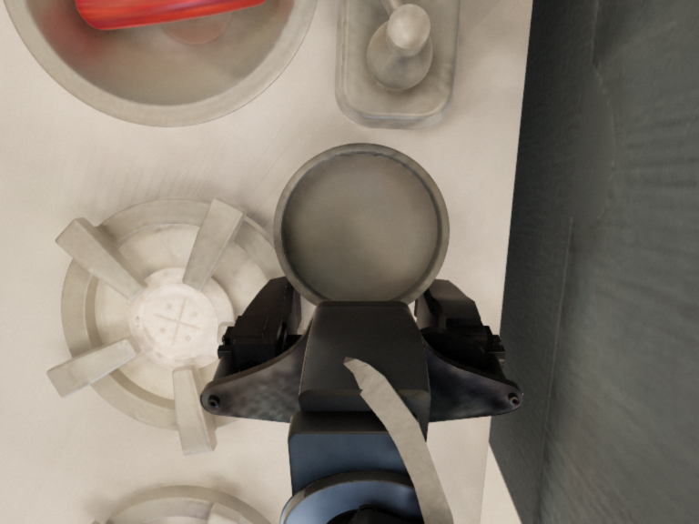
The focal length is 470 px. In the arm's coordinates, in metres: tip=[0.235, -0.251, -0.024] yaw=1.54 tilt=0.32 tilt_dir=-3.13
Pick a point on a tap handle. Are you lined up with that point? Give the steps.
Tap handle: pixel (408, 33)
Spot straight below the gripper: (357, 272)
Gap right in the image ≈ 0.019 m
Gap up in the image ≈ 0.104 m
Image right, in the arm's axes = (cos(yaw), sin(yaw)) = (cos(1.54), sin(1.54)) = (0.031, 1.000)
Image up, in the arm's axes = (-sin(yaw), cos(yaw)) = (-1.000, 0.031)
Move = gap right × image right + gap up × image up = 0.019 × (0.031, 1.000) + 0.104 × (-1.000, 0.031) = (-0.103, 0.022) m
Goal = tip + move = (0.235, -0.251) + (-0.103, 0.022) = (0.132, -0.229) m
Length of the move = √((-0.103)² + 0.022²) = 0.105 m
Lined up (within 0.02 m)? 0.105 ≥ 0.02, so no
